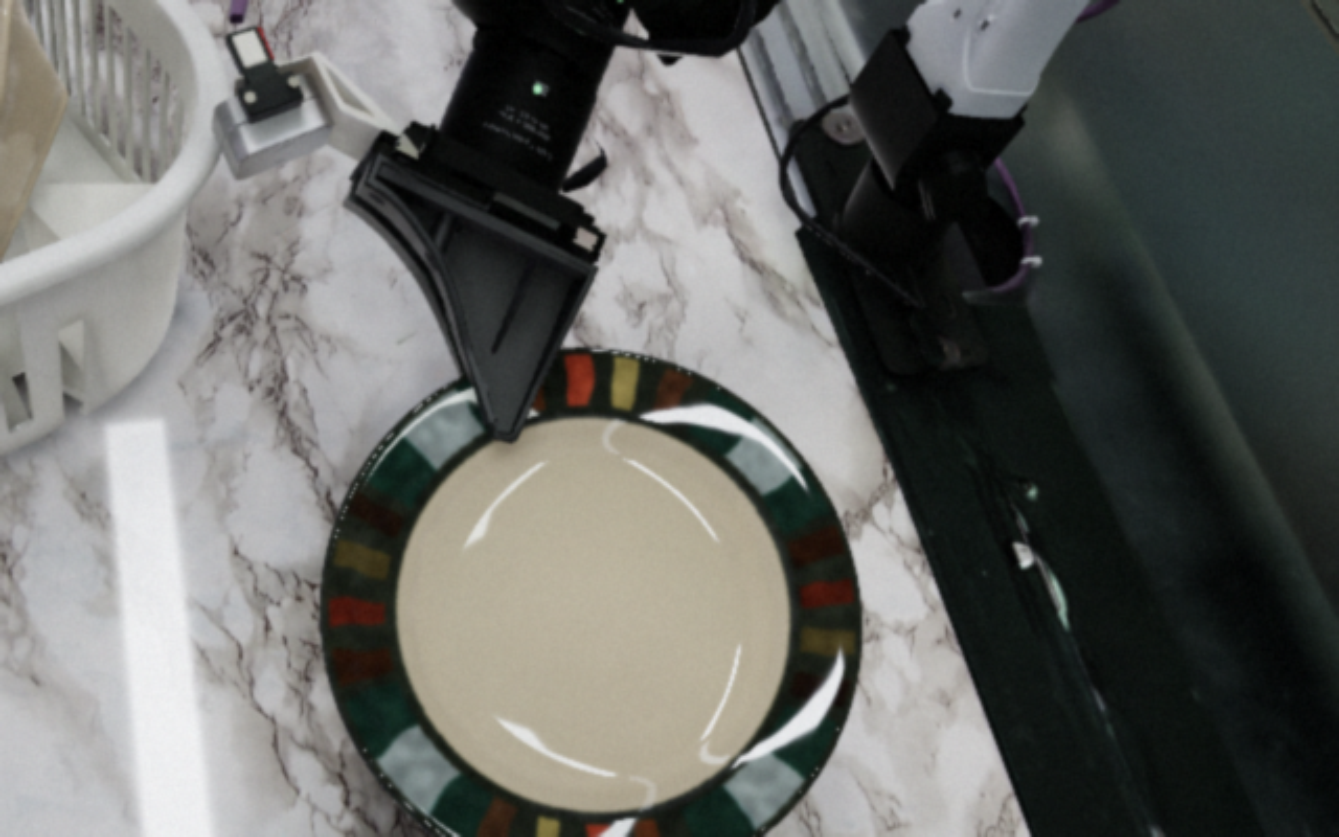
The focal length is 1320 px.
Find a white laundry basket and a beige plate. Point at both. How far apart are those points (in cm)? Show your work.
White laundry basket: pixel (103, 233), depth ≈ 51.4 cm
Beige plate: pixel (473, 660), depth ≈ 53.1 cm
Gap in the image plane ≈ 22.0 cm
Depth gap = 53.1 - 51.4 = 1.7 cm
Straight-line distance = √(gap in the image plane² + depth gap²) = √(22.0² + 1.7²) = 22.1 cm
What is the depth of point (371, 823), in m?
0.58
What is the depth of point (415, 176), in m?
0.52
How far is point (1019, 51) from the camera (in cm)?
66.6
